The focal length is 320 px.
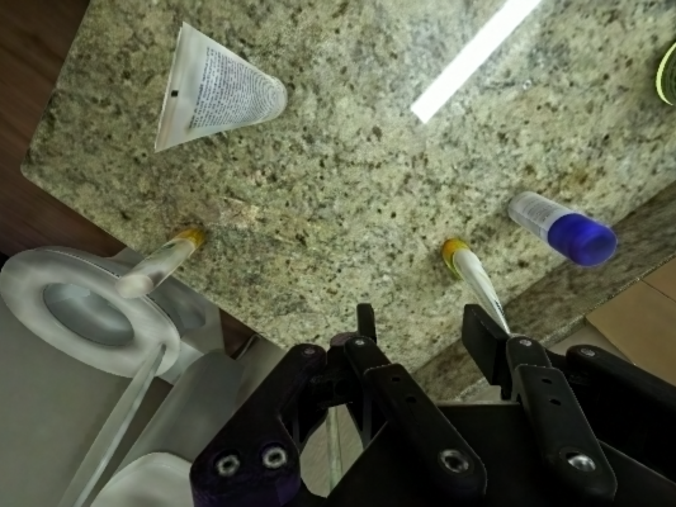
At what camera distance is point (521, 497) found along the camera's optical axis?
0.210 feet

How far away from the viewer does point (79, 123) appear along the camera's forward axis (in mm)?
346

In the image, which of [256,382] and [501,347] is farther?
[256,382]

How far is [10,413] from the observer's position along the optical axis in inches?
42.62

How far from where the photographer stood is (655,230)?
0.325m

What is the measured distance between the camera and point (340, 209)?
1.226 ft

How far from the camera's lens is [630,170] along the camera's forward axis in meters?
0.340

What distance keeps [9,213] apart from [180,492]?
4.413ft

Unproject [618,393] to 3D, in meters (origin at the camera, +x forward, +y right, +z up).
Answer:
(0.106, 0.093, -0.047)

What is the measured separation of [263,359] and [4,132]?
1252mm

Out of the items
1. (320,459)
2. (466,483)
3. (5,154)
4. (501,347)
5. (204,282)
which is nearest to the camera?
(466,483)

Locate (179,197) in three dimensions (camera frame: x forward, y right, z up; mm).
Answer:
(376, -184, 65)

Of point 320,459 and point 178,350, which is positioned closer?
point 320,459

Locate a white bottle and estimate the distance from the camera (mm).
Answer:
(137, 276), 288 mm

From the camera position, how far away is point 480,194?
0.358 metres

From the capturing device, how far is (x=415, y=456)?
0.069 meters

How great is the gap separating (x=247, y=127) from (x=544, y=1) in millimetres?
297

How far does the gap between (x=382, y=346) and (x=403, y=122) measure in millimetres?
297
